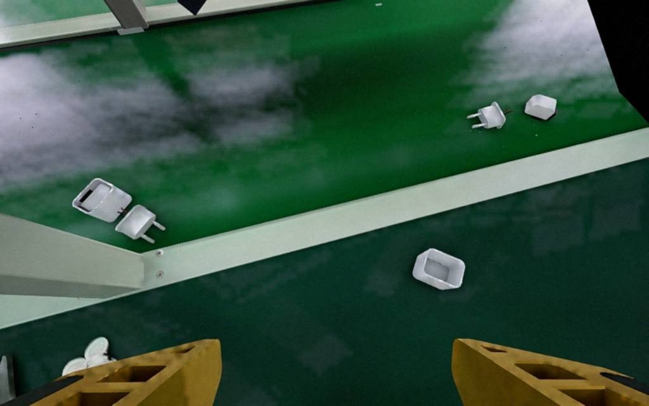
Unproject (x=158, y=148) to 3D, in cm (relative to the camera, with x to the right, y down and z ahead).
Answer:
(-22.6, -7.5, 34.5)

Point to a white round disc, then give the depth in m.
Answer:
(99, 347), 0.246 m

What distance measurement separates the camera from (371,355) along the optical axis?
0.249m

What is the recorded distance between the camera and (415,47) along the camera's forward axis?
1.408 feet

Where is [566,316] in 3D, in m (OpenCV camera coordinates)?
(0.255, 0.119, 0.266)

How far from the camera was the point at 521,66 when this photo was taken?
1.363 ft

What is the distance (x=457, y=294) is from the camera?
0.893 ft

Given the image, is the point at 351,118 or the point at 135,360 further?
the point at 351,118

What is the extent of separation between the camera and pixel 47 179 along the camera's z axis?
12.76 inches

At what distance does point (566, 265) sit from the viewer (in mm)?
286

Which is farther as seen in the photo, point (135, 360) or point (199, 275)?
point (199, 275)

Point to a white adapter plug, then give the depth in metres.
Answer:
(489,113), 0.356 metres

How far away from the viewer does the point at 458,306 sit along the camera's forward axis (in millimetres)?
268

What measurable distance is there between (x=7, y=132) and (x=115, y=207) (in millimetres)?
224

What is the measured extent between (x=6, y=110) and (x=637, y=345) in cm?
83.1

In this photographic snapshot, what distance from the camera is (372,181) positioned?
0.331 metres

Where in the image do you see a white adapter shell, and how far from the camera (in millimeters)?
[443,264], 281 millimeters

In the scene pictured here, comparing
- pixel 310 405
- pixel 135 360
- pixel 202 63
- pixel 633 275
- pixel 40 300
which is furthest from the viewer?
pixel 202 63

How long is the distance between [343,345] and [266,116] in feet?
1.015

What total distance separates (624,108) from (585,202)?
0.671 feet
